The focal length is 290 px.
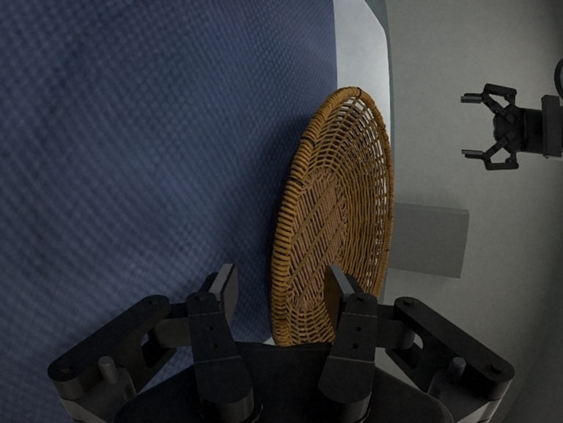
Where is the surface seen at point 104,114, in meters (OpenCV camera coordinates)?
(-0.079, -0.043, 0.107)

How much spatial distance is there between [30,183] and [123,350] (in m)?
0.07

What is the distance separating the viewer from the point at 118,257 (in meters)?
0.12

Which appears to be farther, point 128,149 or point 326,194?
point 326,194

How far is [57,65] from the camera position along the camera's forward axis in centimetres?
8.3

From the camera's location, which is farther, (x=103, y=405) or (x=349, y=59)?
(x=349, y=59)

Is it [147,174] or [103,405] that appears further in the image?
[147,174]

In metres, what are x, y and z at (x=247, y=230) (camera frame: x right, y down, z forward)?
(-0.024, 0.014, 0.201)

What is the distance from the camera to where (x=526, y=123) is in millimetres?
322

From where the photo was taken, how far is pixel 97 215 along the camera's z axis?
0.362 feet

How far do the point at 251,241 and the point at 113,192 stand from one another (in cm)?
11.0

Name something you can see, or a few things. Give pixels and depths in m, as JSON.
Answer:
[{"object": "basket", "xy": [303, 247], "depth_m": 0.264}]

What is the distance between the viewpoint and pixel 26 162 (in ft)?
0.26

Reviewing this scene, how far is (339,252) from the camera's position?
0.34m

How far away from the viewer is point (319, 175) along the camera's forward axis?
0.912 ft

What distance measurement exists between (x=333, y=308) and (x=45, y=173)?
5.48 inches

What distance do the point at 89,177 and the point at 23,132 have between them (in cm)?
3.6

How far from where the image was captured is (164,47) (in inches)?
4.97
